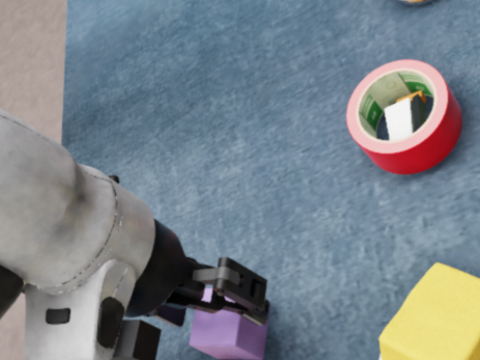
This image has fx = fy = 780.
How much distance separates the camera from the yellow sponge seen at (x=450, y=338)? Roughly is fine. -> 58 cm
how wide the red tape roll seen at (x=366, y=100) is? Roughly is fine. -> 10 cm
distance from camera to the red tape roll seen at (x=366, y=100)? Roughly is fine. -> 76 cm
